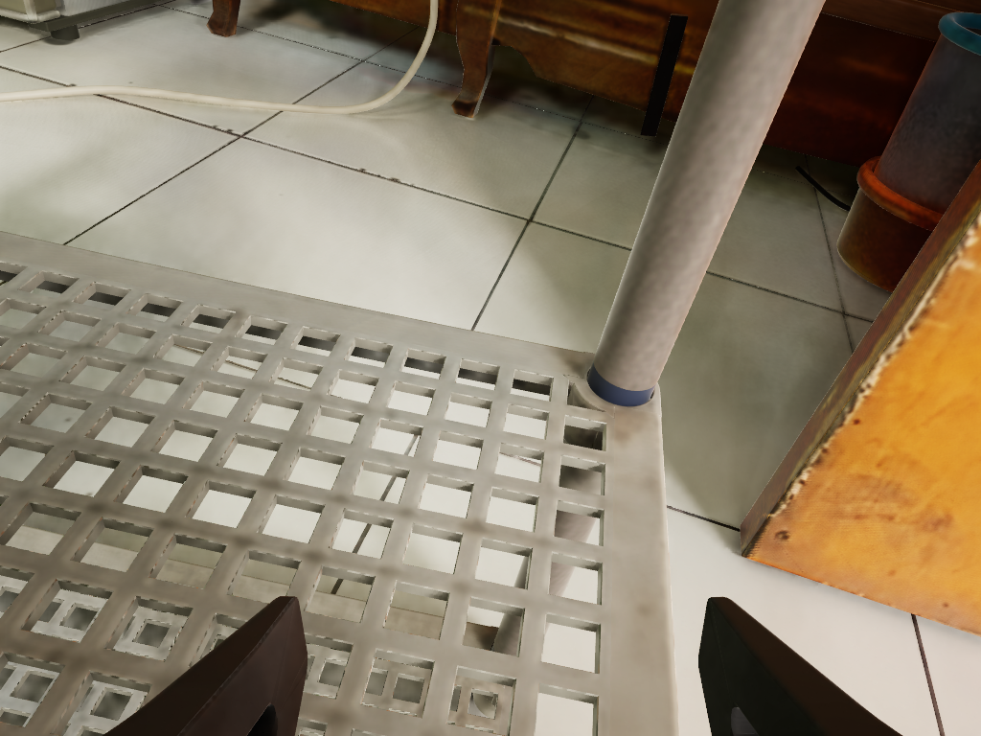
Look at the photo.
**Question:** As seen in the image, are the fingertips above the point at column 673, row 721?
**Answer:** yes

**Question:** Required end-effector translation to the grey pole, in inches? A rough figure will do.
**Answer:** right 2 in, up 2 in, forward 5 in

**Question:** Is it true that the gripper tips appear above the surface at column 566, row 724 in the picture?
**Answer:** yes

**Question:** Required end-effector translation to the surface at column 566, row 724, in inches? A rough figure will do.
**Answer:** right 2 in, down 11 in, forward 8 in

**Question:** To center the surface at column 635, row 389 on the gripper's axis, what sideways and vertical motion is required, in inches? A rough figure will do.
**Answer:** right 2 in, down 1 in

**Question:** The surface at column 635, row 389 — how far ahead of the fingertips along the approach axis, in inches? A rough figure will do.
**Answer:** 5 in

